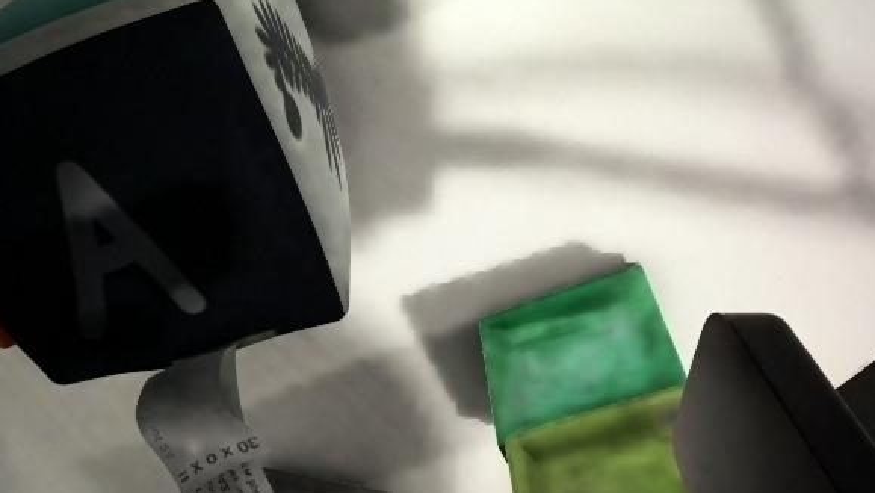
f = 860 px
> Estimate how much forward motion is left before the fingertips draw even with the patterned block at column 64, row 132. In mm, please.
Roughly 60 millimetres.
> Can you see if the spot at column 611, row 229 is left of the fingertips? Reply YES or NO.
NO
> State the lateral offset of the patterned block at column 64, row 132 with respect to the gripper tips. In mm, please.
Maybe 45 millimetres to the left.
